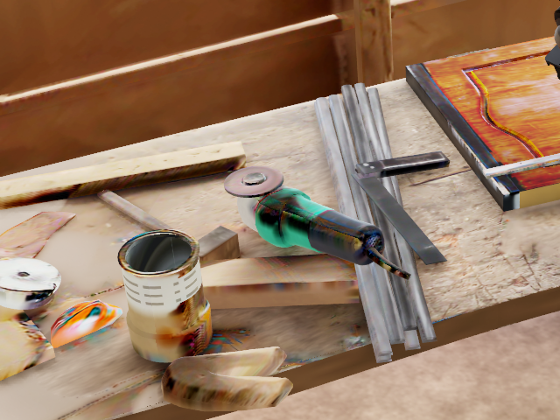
does the grey metal bar at 415,293 sit further than 1 metre away from the lens
(Y/N) Y
The paint tin at 167,320 and the grey metal strip at 523,164: which one is nearer to the camera? paint tin
Please report the distance between the lens and the tan u-shaped block at 201,382. In meters, please. Number only. 1.78
